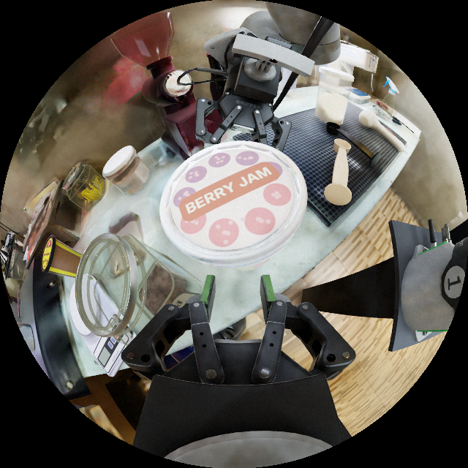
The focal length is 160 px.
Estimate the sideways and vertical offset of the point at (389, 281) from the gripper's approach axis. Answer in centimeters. It's 33.9 cm right and 7.8 cm down in the gripper's frame.
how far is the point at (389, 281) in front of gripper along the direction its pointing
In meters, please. That'd be 0.055 m.
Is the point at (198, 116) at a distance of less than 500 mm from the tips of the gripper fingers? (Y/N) Y
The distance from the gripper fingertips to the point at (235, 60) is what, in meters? The gap is 0.292 m.
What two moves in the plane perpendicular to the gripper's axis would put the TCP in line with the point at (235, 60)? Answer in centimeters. Aligning the claw with the point at (235, 60) in gripper coordinates takes 0.4 cm left and 28.2 cm up.
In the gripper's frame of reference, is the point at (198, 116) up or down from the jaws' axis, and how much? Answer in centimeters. The up/down offset of the point at (198, 116) from the tool axis, in gripper coordinates, is 18.5 cm up.
